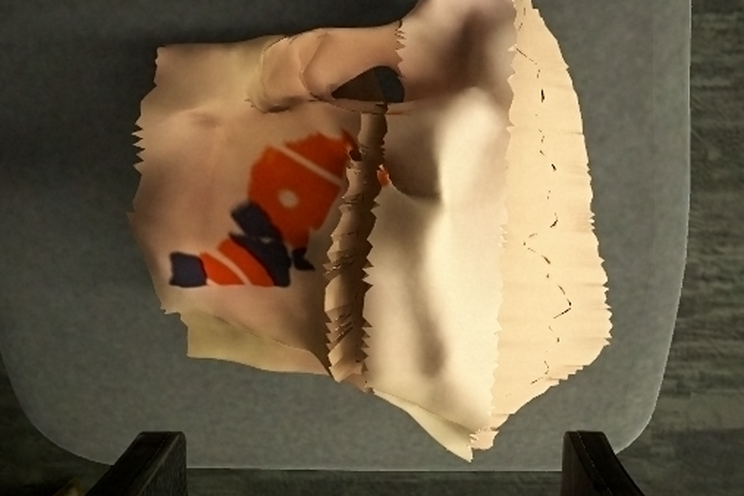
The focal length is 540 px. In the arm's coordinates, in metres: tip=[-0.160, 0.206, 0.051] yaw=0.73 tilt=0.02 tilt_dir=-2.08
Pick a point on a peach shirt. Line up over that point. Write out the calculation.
Peach shirt: at (455, 330)
Where the gripper would land: (396, 311)
Offset right in the picture ~ 0.021 m
Offset up in the picture ~ -0.004 m
Picture right, in the arm's axes = (cos(yaw), sin(yaw)) = (cos(0.73), sin(0.73)) = (0.745, 0.667)
Picture up, in the arm's axes = (-sin(yaw), cos(yaw)) = (-0.667, 0.745)
Move = offset right * picture right + offset up * picture up = 0.021 * (0.745, 0.667) + (-0.004) * (-0.667, 0.745) = (0.018, 0.011) m
Goal = tip + move = (-0.160, 0.206) + (0.018, 0.011) = (-0.142, 0.217) m
Length of the move = sqrt(0.018**2 + 0.011**2) = 0.021 m
Lined up already (within 0.02 m)? 0.021 >= 0.02, so no
